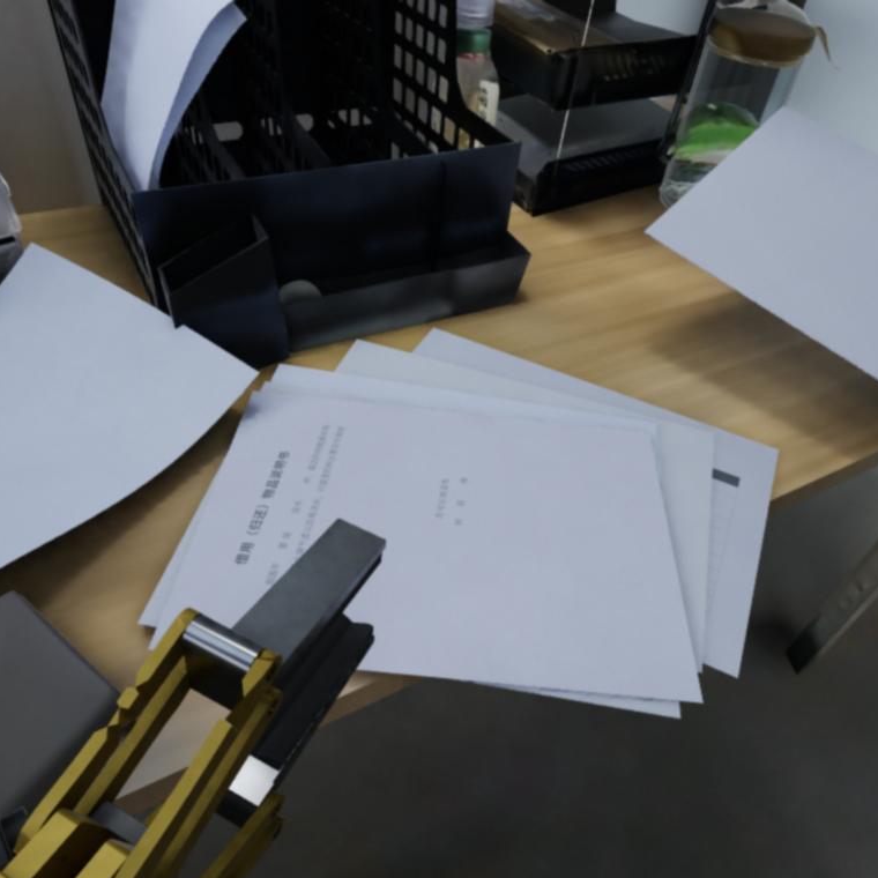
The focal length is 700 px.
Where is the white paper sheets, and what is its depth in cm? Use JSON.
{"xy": [681, 448], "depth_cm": 52.8}
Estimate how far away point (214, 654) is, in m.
0.19
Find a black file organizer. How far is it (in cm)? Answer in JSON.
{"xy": [207, 266], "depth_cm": 52.4}
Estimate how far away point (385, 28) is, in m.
0.73
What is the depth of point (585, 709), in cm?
114.5
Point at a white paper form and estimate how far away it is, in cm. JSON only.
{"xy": [733, 478], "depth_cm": 51.3}
